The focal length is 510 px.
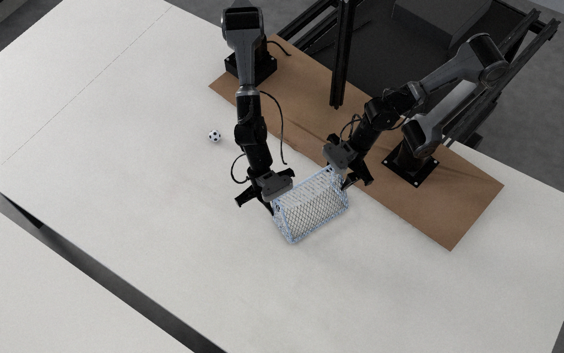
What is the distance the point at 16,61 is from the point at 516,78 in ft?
7.33

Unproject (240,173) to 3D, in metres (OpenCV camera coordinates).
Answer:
(-0.117, -0.009, 1.458)

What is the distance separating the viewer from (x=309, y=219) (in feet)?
4.54

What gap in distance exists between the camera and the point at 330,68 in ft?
5.49

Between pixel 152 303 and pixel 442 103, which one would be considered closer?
pixel 442 103

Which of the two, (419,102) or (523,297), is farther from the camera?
(523,297)

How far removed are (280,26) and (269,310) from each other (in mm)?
1903

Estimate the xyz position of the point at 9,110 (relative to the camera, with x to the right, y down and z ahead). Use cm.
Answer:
(-84.7, -20.6, 159.0)

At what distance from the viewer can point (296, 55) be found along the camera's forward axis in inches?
65.43

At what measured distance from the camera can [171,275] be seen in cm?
131.3

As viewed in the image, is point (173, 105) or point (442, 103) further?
point (173, 105)

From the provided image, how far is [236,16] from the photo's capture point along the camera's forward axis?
3.855 feet

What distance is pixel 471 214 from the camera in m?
1.37

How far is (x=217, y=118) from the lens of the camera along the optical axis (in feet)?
5.11

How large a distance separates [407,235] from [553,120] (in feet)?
4.94

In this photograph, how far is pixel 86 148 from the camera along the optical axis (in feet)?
4.96

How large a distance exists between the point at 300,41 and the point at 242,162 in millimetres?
501

